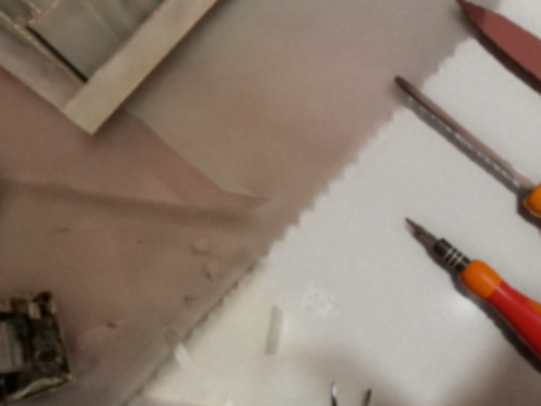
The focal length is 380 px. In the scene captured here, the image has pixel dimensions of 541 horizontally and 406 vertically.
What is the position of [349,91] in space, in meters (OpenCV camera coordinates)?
(0.053, -0.063, 0.237)

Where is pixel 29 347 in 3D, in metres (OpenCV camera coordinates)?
(-0.119, 0.081, 0.228)

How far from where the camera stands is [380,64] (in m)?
0.24

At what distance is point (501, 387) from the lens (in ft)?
0.51

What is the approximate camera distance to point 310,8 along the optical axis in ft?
0.86

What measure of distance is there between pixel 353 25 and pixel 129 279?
19.8 centimetres

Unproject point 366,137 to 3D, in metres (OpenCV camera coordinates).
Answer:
(0.061, -0.036, 0.224)

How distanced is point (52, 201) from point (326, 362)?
0.18m

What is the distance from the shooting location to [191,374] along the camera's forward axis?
202 millimetres

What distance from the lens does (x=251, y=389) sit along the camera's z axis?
0.19 meters

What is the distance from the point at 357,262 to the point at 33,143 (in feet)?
0.66

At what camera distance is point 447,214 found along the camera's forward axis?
0.20m

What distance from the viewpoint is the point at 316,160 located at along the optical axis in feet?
0.74

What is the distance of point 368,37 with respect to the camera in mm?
246

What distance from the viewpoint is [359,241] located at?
0.20 meters
